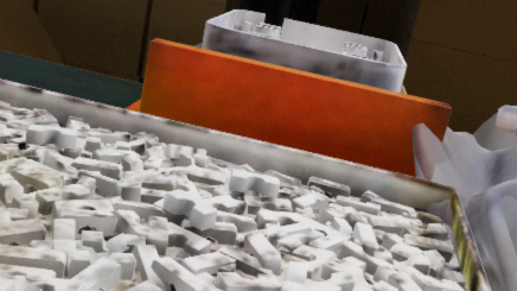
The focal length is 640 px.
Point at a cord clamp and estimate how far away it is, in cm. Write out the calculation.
Location: (267, 185)
Edges: (230, 179), (279, 188)
Size in pixels = √((279 − 230)² + (188 − 179)²) = 50 px
Physical size ≈ 1.7 cm
Distance from the camera = focal length × physical size / size in pixels = 640 × 1.7 / 50 = 21.8 cm
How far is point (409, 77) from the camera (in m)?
1.954
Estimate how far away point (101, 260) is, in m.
0.157
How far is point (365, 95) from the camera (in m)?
0.281
